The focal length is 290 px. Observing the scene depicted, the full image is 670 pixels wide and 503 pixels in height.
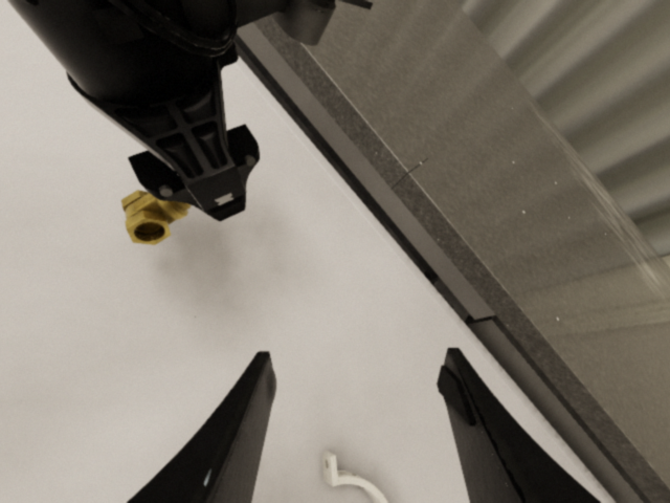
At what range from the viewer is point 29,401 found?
8.17 inches

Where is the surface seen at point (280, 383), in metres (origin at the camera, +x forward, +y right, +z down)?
(0.272, -0.050, 0.123)

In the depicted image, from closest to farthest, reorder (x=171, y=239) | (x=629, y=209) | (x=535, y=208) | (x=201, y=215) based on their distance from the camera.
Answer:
(x=171, y=239) < (x=201, y=215) < (x=535, y=208) < (x=629, y=209)

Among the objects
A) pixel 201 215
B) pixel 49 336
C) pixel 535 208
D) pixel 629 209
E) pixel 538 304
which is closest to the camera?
pixel 49 336

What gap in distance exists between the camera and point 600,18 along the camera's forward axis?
51.3cm

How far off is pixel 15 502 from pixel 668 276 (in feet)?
3.146

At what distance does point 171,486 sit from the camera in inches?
2.78

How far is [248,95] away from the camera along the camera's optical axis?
38.7 cm

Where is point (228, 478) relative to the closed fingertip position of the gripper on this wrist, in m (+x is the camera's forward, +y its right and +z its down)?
(-0.040, -0.039, 0.014)

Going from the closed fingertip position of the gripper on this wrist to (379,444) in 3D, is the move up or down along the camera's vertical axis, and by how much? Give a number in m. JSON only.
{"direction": "down", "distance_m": 0.148}

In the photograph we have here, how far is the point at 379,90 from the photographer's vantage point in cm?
35.3

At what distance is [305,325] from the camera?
0.302 metres

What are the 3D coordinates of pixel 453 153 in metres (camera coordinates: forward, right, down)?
(0.372, 0.160, -0.131)

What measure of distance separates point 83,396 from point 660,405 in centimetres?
64.1

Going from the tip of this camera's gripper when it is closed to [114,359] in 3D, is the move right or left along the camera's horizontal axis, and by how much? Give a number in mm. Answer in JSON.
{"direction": "left", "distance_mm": 179}

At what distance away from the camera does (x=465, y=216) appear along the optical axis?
331 millimetres

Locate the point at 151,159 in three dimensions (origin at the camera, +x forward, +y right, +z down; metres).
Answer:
(0.138, -0.084, -0.042)

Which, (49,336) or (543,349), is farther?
(543,349)

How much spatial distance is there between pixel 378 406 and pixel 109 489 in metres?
0.221

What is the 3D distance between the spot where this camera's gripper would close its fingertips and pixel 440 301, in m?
0.306

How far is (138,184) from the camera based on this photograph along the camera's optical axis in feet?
0.948

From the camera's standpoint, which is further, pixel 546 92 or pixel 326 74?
pixel 546 92

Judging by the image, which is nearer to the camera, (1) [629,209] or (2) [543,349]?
(2) [543,349]

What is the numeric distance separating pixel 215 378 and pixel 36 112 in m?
0.288

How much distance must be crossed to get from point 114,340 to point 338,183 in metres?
0.288

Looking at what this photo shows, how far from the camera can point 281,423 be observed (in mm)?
260

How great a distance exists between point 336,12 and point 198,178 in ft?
1.304
